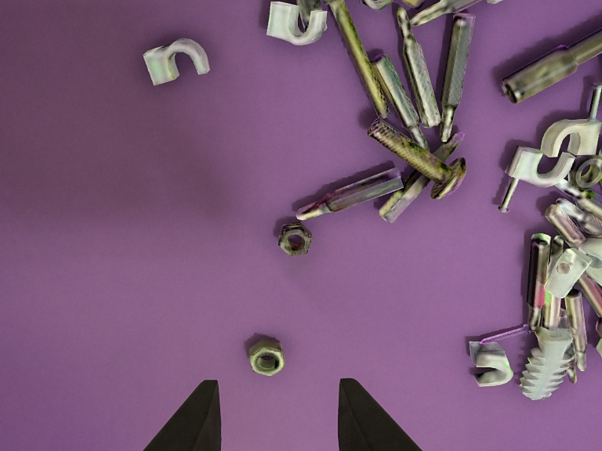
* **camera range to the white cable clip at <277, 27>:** 5.0 inches
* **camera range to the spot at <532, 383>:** 7.0 inches
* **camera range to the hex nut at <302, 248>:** 6.1 inches
